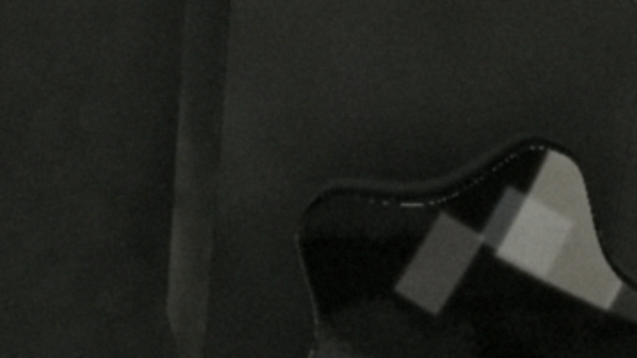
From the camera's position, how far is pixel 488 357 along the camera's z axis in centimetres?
18.3

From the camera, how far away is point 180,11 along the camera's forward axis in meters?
0.302

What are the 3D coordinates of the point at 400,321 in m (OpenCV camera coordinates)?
(0.010, 0.018, 0.183)

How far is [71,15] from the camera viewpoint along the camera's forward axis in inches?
11.91

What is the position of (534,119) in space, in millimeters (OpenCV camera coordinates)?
(32, -9, 219)

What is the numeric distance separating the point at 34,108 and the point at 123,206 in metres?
0.028

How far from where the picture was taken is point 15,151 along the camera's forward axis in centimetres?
31.1

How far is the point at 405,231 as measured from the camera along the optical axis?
181 millimetres

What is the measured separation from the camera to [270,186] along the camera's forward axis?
0.734 feet

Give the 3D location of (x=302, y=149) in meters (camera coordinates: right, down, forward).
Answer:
(-0.002, -0.004, 0.222)

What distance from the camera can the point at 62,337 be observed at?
1.060ft

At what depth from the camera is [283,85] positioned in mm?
219

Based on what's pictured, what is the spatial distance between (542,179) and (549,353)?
0.072 feet

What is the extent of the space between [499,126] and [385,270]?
4.6 centimetres

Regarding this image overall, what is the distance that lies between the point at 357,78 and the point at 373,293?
4.6 centimetres

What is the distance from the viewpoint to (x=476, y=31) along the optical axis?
0.708 feet
